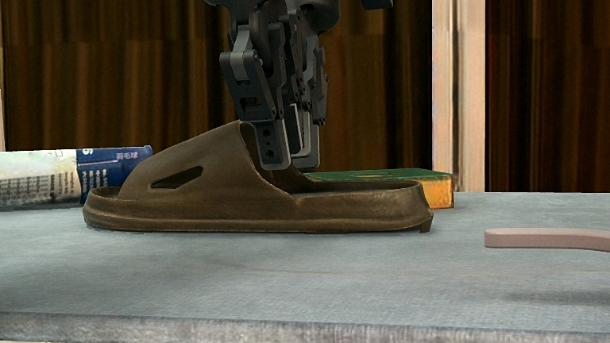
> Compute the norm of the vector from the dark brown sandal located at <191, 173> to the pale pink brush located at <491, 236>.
roughly 44.8 cm
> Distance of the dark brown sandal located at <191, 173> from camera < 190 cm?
yep
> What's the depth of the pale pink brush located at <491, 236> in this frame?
roughly 74.4 cm
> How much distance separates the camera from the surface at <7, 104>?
roughly 157.3 cm
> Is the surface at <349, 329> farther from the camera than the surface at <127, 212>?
nope
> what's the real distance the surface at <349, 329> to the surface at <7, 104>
roughly 97.2 cm
